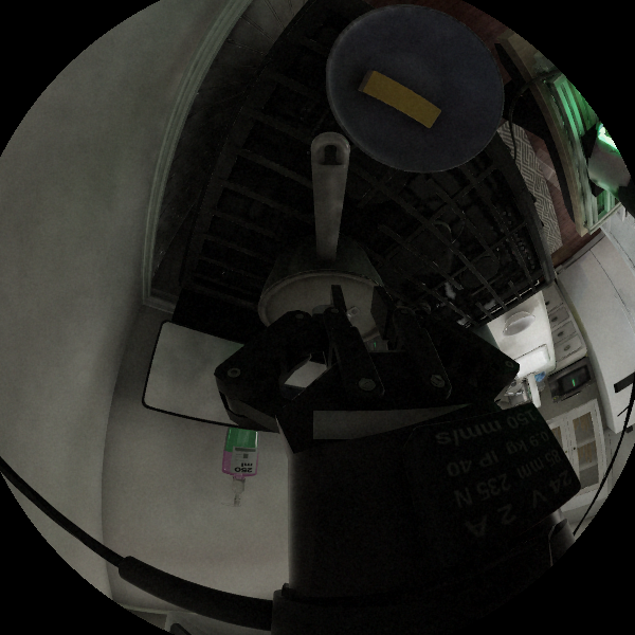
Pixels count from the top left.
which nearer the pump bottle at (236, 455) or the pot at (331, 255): The pot
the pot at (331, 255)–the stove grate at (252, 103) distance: 20cm
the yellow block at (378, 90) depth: 15cm
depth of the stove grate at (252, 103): 18cm
